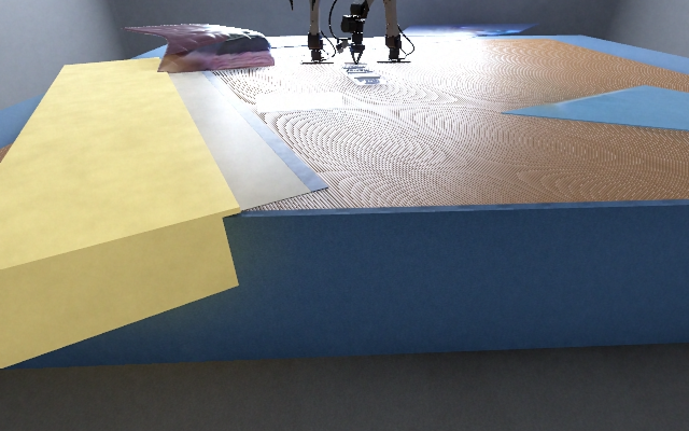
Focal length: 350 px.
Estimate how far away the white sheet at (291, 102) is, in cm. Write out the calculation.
Physical size ≈ 33.8 cm
Edge pixels: (257, 104), (342, 101)
Apparent size = √((342 − 257)² + (104 − 101)²) = 85 px
Depth = focal length × physical size ÷ apparent size = 350 × 33.8 ÷ 85 = 139.2 cm
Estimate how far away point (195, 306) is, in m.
0.867
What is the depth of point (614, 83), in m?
1.621
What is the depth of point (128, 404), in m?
0.896
